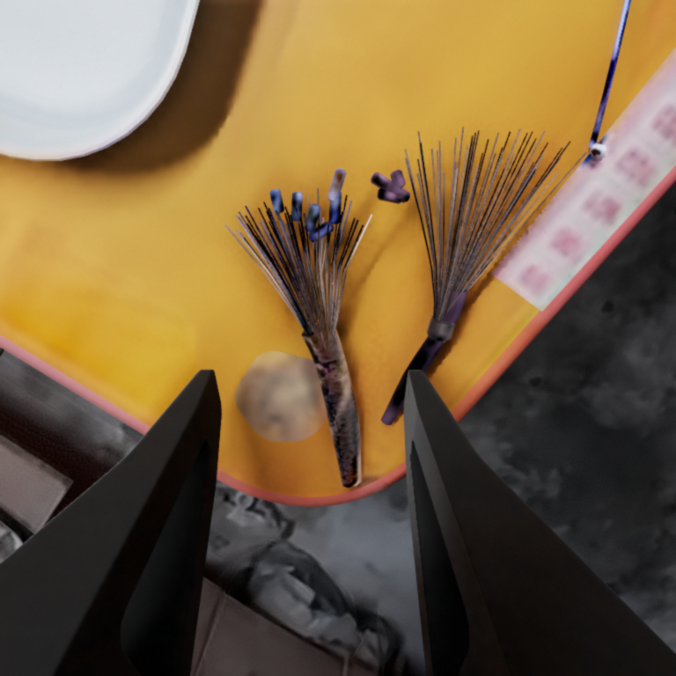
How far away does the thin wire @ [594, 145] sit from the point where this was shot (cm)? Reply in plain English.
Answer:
Seen from the camera, the thin wire @ [594, 145] lies at a depth of 12.4 cm.
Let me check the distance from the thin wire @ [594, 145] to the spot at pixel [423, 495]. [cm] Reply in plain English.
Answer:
The thin wire @ [594, 145] and the spot at pixel [423, 495] are 7.9 cm apart.
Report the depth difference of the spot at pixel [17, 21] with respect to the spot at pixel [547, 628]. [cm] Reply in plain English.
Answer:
The depth of the spot at pixel [17, 21] exceeds that of the spot at pixel [547, 628] by 5.3 cm.
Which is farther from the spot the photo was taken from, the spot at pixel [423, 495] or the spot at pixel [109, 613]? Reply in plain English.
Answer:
Between the spot at pixel [423, 495] and the spot at pixel [109, 613], the one lying at greater depth is the spot at pixel [423, 495].
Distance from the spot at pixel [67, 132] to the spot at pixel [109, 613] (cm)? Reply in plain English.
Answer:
The 3D distance between the spot at pixel [109, 613] and the spot at pixel [67, 132] comes to 9.3 cm.
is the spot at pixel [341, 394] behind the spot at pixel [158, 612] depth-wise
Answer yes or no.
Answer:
Yes.
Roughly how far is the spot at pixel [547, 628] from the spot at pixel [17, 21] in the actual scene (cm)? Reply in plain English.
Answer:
The Euclidean distance from the spot at pixel [547, 628] to the spot at pixel [17, 21] measures 14.0 cm.
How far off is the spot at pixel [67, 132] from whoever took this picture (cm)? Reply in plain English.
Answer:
The spot at pixel [67, 132] is at a depth of 12.4 cm.
